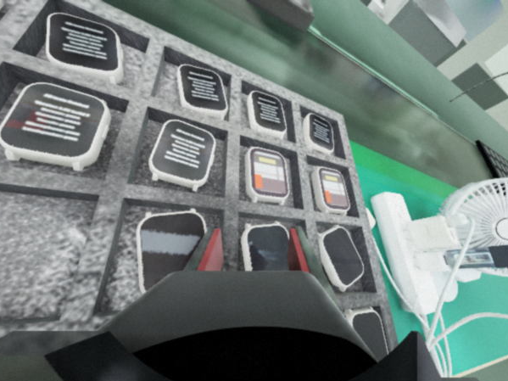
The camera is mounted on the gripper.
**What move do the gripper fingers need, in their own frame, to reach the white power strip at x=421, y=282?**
To bring the fingertips to the white power strip at x=421, y=282, the gripper must move 24.0 centimetres right, 14.8 centimetres down and 11.0 centimetres forward.

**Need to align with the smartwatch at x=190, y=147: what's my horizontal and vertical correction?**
Centering the claw on the smartwatch at x=190, y=147 means moving it 4.7 centimetres left and 5.1 centimetres up.

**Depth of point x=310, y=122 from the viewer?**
Point x=310, y=122 lies at roughly 20.6 centimetres from the camera.

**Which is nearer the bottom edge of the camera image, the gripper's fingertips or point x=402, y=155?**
The gripper's fingertips are closer to the bottom edge than point x=402, y=155.

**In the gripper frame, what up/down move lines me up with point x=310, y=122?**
The up/down offset of point x=310, y=122 from the tool axis, in the gripper frame, is 6.7 centimetres up.

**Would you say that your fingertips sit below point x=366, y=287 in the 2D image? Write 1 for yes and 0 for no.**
0.

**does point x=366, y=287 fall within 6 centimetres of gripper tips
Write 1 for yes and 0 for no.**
0

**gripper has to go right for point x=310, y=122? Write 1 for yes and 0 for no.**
1

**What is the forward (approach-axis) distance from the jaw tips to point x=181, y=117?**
The axial distance from the jaws to point x=181, y=117 is 6.1 centimetres.

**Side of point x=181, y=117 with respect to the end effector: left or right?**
With respect to the fingers, point x=181, y=117 is located on the left.

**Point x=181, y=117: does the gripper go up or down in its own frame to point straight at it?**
In the gripper's own frame, the vertical direction toward point x=181, y=117 is up.

